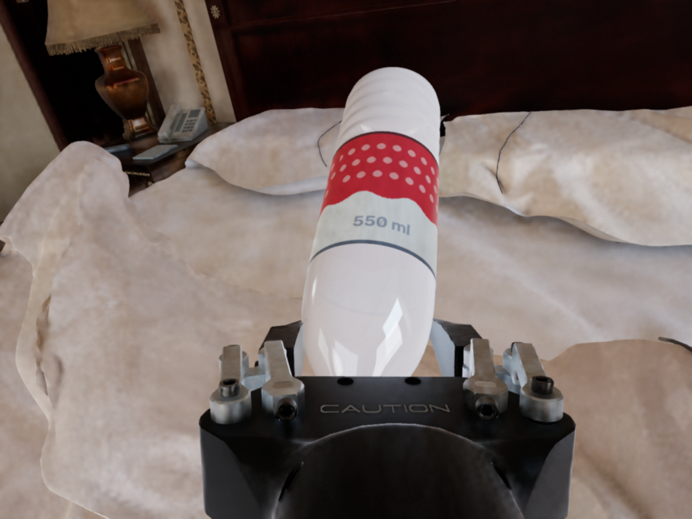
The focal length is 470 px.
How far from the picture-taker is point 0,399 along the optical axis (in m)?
0.720

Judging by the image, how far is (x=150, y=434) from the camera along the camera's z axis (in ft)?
1.310

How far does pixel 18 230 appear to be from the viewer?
105.4 centimetres

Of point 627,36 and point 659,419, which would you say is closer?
point 659,419

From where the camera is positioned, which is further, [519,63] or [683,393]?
[519,63]

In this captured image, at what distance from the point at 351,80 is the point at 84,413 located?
5.068 feet

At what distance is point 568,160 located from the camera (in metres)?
1.086

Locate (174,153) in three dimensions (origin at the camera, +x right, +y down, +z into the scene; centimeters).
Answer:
(-69.3, -42.7, 188.9)

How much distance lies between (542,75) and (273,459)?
1.532 meters

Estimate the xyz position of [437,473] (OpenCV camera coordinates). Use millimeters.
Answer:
(15, 34, 75)

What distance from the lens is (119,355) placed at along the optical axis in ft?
1.519

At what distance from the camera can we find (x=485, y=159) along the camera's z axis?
1169 mm

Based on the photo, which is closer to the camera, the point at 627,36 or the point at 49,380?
the point at 49,380

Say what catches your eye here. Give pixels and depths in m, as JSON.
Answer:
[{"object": "white bottle", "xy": [363, 226], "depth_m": 0.212}, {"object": "telephone", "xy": [190, 137], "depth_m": 2.019}, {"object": "pillow", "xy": [244, 152], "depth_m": 1.579}]

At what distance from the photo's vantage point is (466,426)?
0.112 meters

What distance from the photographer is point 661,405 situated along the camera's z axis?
33.1 cm

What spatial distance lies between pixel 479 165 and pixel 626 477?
0.965 meters
